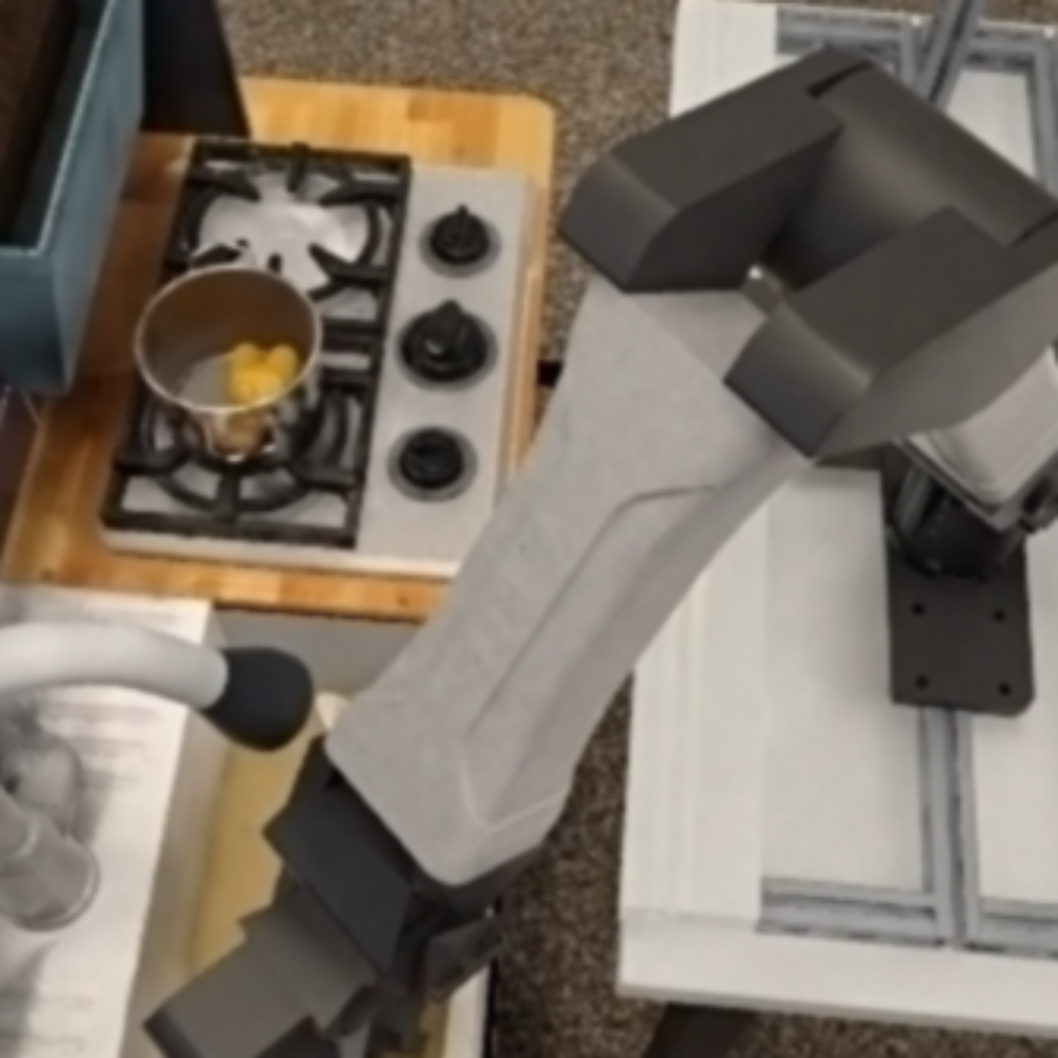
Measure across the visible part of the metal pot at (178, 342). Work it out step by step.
True span ≈ 9.4 cm
Edges: (154, 395), (321, 323)
Span in the image = √((321 - 154)² + (395 - 323)²) = 182 px
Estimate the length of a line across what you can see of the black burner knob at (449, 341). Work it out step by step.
True span ≈ 4.6 cm
Edges: (415, 372), (473, 321)
Span in the image = √((473 - 415)² + (372 - 321)²) = 77 px
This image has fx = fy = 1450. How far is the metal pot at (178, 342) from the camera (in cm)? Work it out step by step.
Distance = focal length · true span / span in the image = 1450 · 9.4 / 182 = 74.9 cm
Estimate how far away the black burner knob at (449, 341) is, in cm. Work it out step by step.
Distance = focal length · true span / span in the image = 1450 · 4.6 / 77 = 86.6 cm
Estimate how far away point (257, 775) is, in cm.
82.5
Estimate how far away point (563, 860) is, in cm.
125.5
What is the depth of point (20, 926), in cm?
67.8
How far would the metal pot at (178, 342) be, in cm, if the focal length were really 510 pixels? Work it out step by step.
Distance = focal length · true span / span in the image = 510 · 9.4 / 182 = 26.3 cm
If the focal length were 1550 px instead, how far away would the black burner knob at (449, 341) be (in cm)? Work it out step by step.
Distance = focal length · true span / span in the image = 1550 · 4.6 / 77 = 92.6 cm
